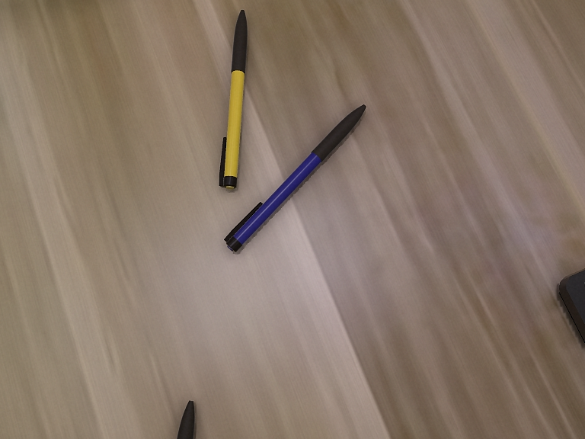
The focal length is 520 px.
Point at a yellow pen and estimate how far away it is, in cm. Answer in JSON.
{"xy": [228, 146], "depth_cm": 38.1}
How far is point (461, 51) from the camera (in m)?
0.406
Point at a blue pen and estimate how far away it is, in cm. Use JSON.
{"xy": [311, 161], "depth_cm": 37.6}
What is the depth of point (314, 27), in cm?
41.4
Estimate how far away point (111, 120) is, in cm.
39.8
